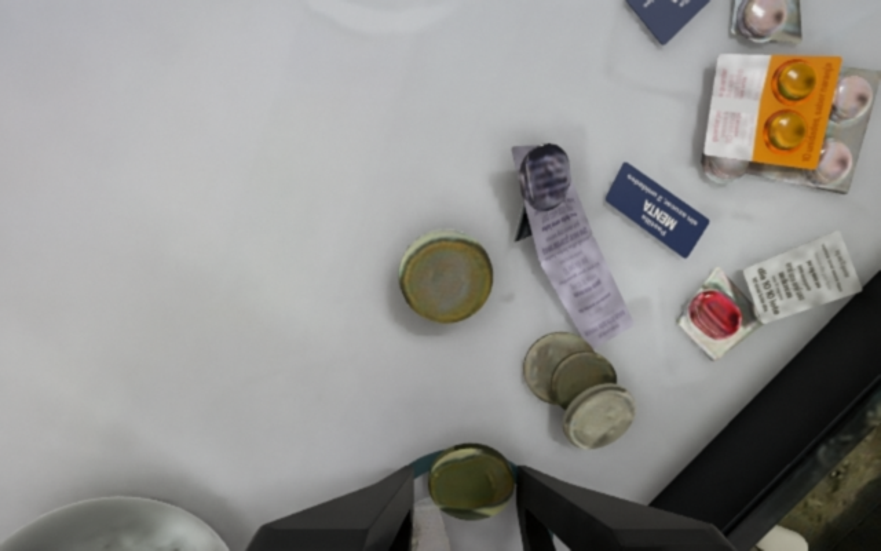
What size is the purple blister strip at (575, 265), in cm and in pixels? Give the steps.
Actual size ≈ 6.5 cm
Edges: (528, 146), (606, 341)
Apparent size = √((606 - 528)² + (341 - 146)²) = 210 px
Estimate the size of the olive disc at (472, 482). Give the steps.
Actual size ≈ 2.7 cm
Edges: (428, 482), (514, 482)
Apparent size = 514 - 428 = 86 px
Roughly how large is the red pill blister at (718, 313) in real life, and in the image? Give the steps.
Actual size ≈ 2.0 cm
Edges: (692, 338), (742, 293)
Apparent size = √((742 - 692)² + (338 - 293)²) = 67 px
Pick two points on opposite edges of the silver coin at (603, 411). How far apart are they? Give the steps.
Actual size ≈ 2.3 cm
Edges: (572, 443), (626, 389)
Apparent size = √((626 - 572)² + (443 - 389)²) = 76 px
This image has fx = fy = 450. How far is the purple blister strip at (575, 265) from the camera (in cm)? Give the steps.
Distance from the camera = focal length · actual size / apparent size = 450 · 6.5 / 210 = 13.9 cm
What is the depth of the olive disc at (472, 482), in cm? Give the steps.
Distance from the camera = focal length · actual size / apparent size = 450 · 2.7 / 86 = 14.1 cm
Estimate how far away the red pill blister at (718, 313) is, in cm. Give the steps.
Distance from the camera = focal length · actual size / apparent size = 450 · 2.0 / 67 = 13.4 cm
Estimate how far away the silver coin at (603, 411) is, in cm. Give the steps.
Distance from the camera = focal length · actual size / apparent size = 450 · 2.3 / 76 = 13.6 cm
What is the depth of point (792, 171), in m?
0.135
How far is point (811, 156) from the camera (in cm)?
13.1
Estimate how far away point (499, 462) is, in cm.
13.9
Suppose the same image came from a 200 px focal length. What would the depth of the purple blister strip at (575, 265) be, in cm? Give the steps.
Distance from the camera = focal length · actual size / apparent size = 200 · 6.5 / 210 = 6.2 cm
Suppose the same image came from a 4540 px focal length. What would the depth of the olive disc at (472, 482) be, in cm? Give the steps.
Distance from the camera = focal length · actual size / apparent size = 4540 · 2.7 / 86 = 142.5 cm
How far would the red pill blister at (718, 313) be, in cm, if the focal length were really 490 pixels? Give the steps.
Distance from the camera = focal length · actual size / apparent size = 490 · 2.0 / 67 = 14.6 cm
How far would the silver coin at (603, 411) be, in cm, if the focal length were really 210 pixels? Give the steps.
Distance from the camera = focal length · actual size / apparent size = 210 · 2.3 / 76 = 6.4 cm
